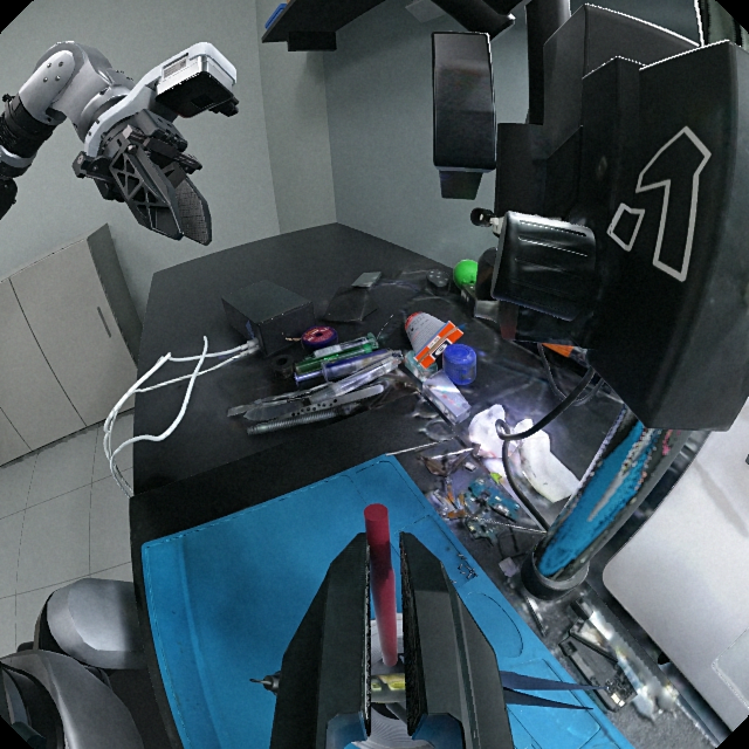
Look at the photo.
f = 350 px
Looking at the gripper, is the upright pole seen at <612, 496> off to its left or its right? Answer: I'm going with right.
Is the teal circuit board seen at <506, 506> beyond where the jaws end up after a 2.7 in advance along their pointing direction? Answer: yes
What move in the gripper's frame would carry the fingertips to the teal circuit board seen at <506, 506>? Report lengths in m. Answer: The hand-frame displacement from the fingertips to the teal circuit board seen at <506, 506> is 0.099 m right, 0.106 m down and 0.122 m forward.
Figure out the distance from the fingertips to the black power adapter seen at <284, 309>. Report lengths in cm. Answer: Approximately 41.0 cm.
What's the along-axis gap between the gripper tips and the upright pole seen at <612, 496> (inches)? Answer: Something like 1.1 in.
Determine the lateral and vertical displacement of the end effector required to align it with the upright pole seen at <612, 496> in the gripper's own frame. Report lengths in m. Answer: It's 0.102 m right and 0.019 m down in the gripper's frame.
